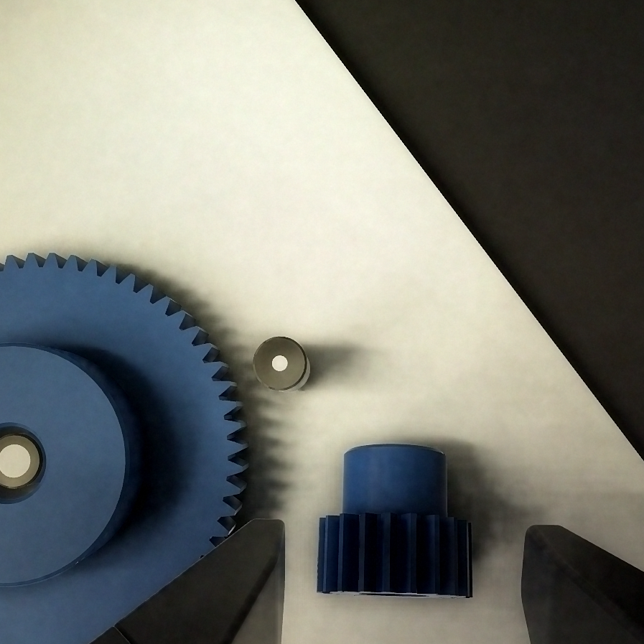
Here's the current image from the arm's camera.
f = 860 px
**Question:** what depth is the spot at pixel <6, 607> at
Answer in a sentence.
**Answer:** The camera sees the spot at pixel <6, 607> at a depth of 12.7 cm.

**Question:** Guess how far the spot at pixel <130, 26> is from the lens. Answer in a sentence.
**Answer:** From where the picture was taken, the spot at pixel <130, 26> is about 14.6 cm away.

**Question:** closer one? the spot at pixel <92, 520> / the spot at pixel <291, 423>
Answer in a sentence.
**Answer:** Between the spot at pixel <291, 423> and the spot at pixel <92, 520>, the nearer to the camera turns out to be the spot at pixel <92, 520>.

**Question:** Taking depth into account, what's the distance between the spot at pixel <70, 95> and the spot at pixel <130, 26>? Answer in a sentence.
**Answer:** Taking depth into account, the spot at pixel <70, 95> and the spot at pixel <130, 26> are 1.5 cm apart.

**Question:** How far away does the spot at pixel <448, 109> sit from the point where this was shot? Answer in a sentence.
**Answer:** The spot at pixel <448, 109> lies at roughly 15.0 cm from the camera.

**Question:** how far away is the spot at pixel <323, 432> from the camera in this shot
Answer in a sentence.
**Answer:** The camera depth at the spot at pixel <323, 432> is 13.9 cm.

